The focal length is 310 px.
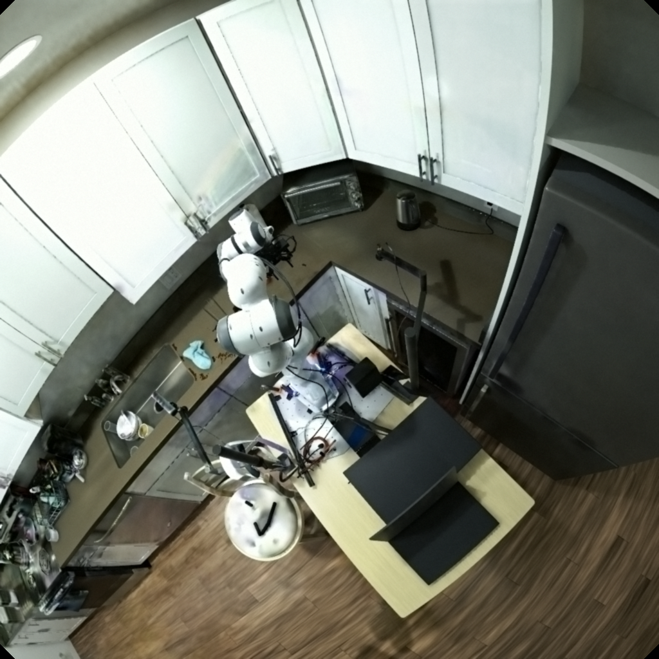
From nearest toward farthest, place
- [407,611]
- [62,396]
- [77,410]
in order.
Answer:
[407,611], [62,396], [77,410]

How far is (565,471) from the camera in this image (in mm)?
1272

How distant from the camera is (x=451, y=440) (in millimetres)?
1071

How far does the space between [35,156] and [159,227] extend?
2.094 ft

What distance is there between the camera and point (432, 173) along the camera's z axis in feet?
3.460

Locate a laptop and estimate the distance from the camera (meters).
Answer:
(455, 530), 0.948 meters

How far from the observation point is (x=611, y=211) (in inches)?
15.63

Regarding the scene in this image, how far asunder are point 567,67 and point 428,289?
1100 millimetres

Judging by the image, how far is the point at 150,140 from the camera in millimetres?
925

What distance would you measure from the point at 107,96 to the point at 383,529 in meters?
1.755

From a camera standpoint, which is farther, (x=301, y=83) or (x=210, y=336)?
(x=210, y=336)

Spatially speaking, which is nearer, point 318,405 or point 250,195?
point 318,405

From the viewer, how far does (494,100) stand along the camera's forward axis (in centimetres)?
66.9

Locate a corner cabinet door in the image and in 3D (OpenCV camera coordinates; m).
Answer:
[286, 64], at (-0.177, -1.079, 0.952)

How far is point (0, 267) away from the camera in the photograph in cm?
68.8

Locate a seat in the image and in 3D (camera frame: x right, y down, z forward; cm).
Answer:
[287,522], at (-20.0, 92.7, 130.7)

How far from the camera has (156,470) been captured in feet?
4.746

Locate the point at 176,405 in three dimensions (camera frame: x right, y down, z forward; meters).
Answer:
(-0.646, 0.321, 1.188)

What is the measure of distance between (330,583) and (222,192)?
2365mm

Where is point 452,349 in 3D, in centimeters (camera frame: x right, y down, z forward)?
(60.0, 9.5, 144.7)
